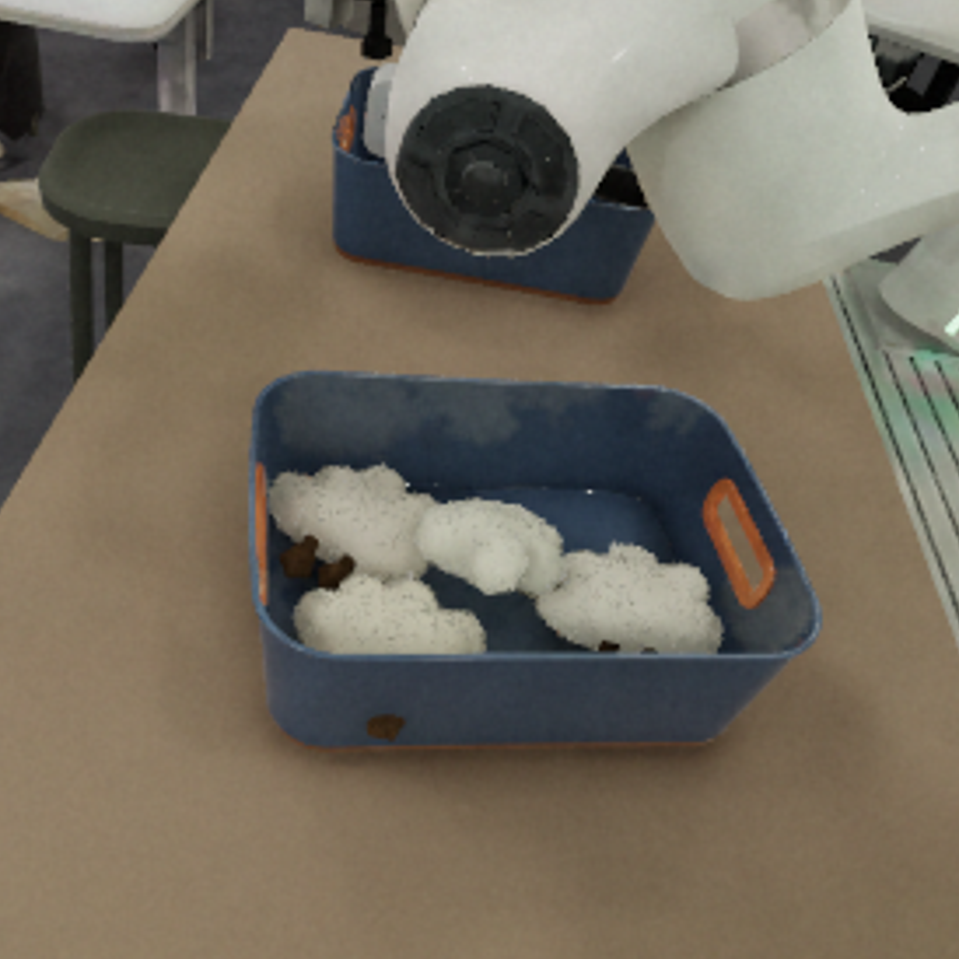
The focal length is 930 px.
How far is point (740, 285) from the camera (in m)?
0.40
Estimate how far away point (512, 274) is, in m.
0.79
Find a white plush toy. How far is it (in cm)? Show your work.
Pixel: (673, 621)
Opposite edges: (539, 598), (706, 598)
Size in the image = 706 - 539 = 167 px
Real size ≈ 9.6 cm
Depth = focal length × real size / size in the image = 930 × 9.6 / 167 = 53.5 cm
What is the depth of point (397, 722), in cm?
45.3
